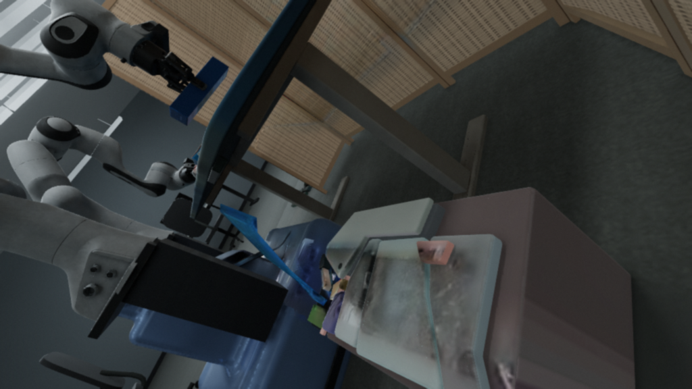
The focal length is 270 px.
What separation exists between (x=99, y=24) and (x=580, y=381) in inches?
45.02

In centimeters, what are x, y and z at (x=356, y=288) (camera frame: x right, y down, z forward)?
(2.1, 19.2, 55.4)

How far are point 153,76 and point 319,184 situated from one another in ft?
4.06

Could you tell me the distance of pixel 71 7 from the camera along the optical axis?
0.63 m

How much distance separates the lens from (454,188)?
0.90 metres

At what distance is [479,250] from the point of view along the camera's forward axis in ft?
1.20

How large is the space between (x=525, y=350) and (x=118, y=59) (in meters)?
2.19

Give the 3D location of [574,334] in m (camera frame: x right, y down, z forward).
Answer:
(0.307, 0.188, 0.363)

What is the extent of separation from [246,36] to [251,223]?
1.33 meters

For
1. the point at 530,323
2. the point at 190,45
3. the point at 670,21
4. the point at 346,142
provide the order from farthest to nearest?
1. the point at 346,142
2. the point at 190,45
3. the point at 670,21
4. the point at 530,323

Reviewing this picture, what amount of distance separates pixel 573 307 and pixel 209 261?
714 millimetres

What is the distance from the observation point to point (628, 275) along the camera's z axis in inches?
19.37

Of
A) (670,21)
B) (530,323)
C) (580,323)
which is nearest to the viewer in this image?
(530,323)

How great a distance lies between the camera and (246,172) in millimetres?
1519

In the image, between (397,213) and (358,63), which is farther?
(358,63)

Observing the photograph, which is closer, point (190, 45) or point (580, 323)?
point (580, 323)

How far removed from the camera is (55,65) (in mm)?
682

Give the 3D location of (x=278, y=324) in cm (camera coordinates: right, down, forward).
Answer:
(-18.7, 35.8, 74.6)

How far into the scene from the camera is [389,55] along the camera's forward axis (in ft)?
4.38

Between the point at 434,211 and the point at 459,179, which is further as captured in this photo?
the point at 459,179

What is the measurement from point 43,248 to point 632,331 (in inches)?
43.73

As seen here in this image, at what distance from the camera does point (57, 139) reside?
1017 mm

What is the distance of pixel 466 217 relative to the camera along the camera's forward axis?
44.2 cm
